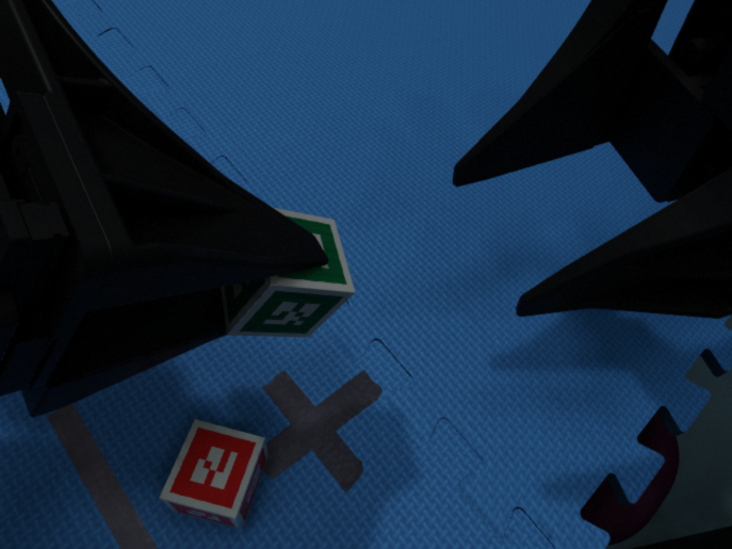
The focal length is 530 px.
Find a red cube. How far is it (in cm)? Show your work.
Location: (207, 474)
Opposite edges: (199, 517), (230, 428)
Apparent size = sqrt((230 - 199)^2 + (517 - 428)^2) = 94 px
Actual size ≈ 4.0 cm
Distance = focal length * actual size / apparent size = 530 * 4.0 / 94 = 22.6 cm
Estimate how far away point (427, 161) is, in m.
0.40
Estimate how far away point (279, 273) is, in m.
0.17
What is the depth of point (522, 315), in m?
0.19
